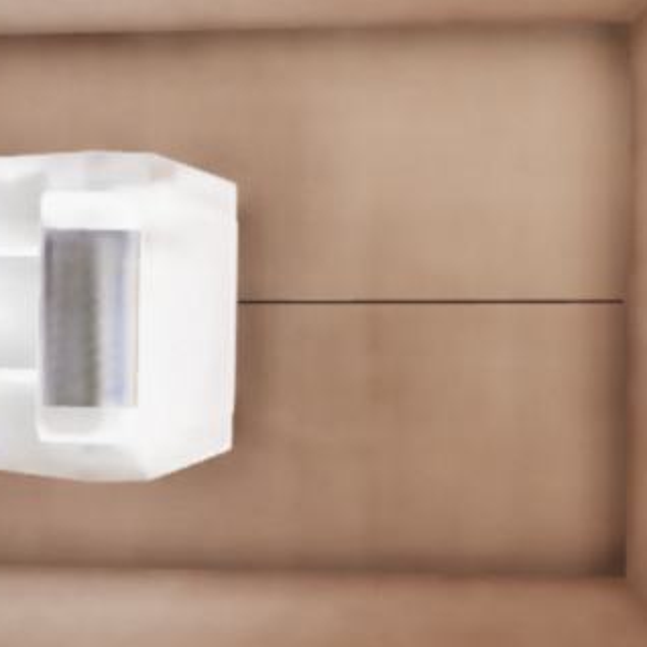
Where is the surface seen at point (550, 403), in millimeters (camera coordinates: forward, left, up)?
(204, -41, -15)

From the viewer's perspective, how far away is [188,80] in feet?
0.672

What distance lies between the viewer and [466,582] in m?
0.199

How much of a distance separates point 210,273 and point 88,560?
2.84 inches

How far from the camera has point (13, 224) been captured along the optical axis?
0.150 metres

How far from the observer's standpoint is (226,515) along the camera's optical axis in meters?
0.206

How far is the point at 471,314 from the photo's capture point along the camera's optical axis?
0.204 meters

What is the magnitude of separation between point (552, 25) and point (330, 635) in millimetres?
115

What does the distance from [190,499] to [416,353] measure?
0.050 meters

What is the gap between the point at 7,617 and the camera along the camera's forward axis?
17.3 centimetres

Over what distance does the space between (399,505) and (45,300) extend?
0.093m

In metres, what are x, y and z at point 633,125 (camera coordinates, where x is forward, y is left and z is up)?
(0.200, -0.055, 0.035)

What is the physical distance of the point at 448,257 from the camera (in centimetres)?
20.4

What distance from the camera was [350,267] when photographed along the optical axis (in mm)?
204

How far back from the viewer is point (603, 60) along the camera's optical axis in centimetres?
20.3

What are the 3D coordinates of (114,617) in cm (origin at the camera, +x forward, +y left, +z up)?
(17.4, 3.3, -4.7)
